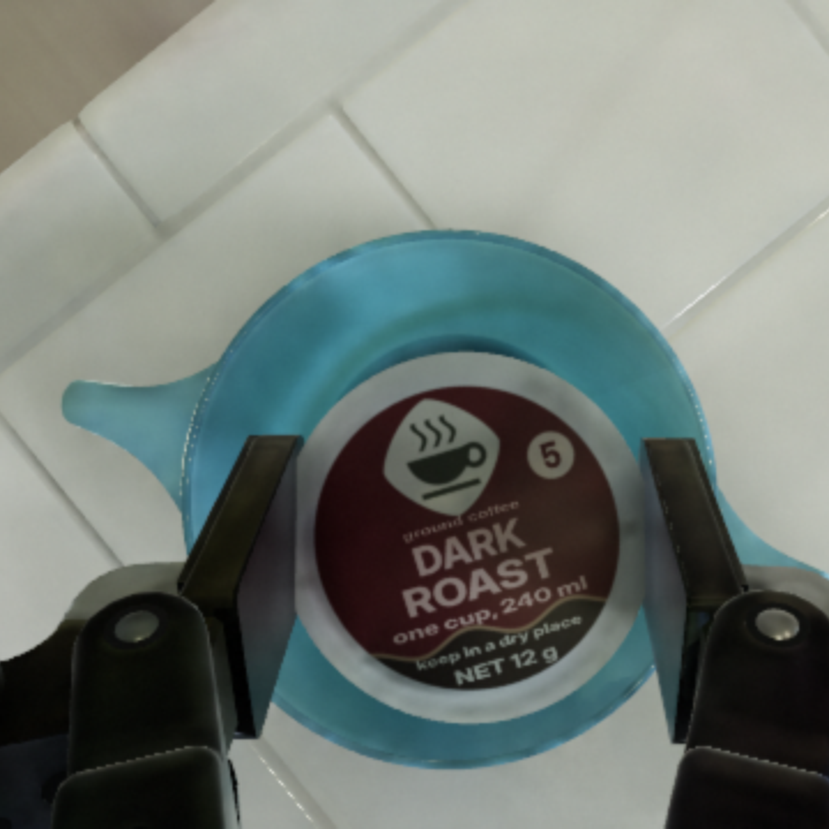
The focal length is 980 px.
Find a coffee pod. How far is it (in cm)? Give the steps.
Pixel: (505, 503)
Endpoints: (469, 352), (469, 722)
Apparent span = 722 - 352 = 370 px
True span ≈ 5.0 cm
Depth = focal length · true span / apparent span = 980 · 5.0 / 370 = 13.2 cm
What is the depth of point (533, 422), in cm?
13.2
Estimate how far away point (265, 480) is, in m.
0.12
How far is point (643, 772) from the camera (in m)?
0.24
